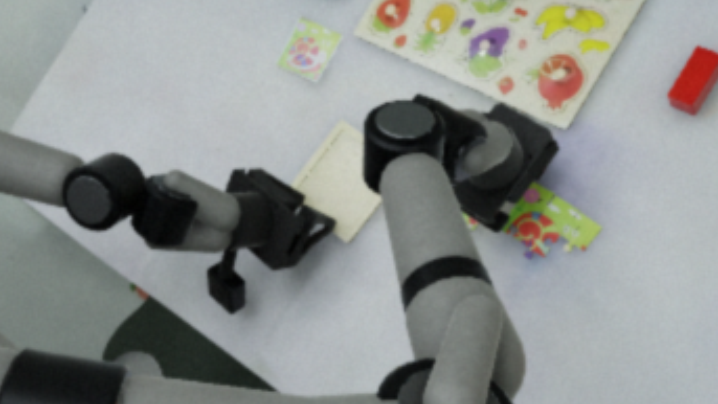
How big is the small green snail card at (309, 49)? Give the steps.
True size ~ 6.6 cm
Edge pixels: (296, 75), (322, 25)
Apparent size = sqrt((322 - 296)**2 + (75 - 25)**2) = 56 px
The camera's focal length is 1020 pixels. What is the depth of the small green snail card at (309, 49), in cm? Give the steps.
Depth = focal length * true size / apparent size = 1020 * 6.6 / 56 = 120.2 cm
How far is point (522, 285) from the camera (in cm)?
101.6
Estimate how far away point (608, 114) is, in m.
1.02
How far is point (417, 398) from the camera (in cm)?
59.6
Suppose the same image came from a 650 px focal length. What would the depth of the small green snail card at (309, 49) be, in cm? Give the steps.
Depth = focal length * true size / apparent size = 650 * 6.6 / 56 = 76.6 cm
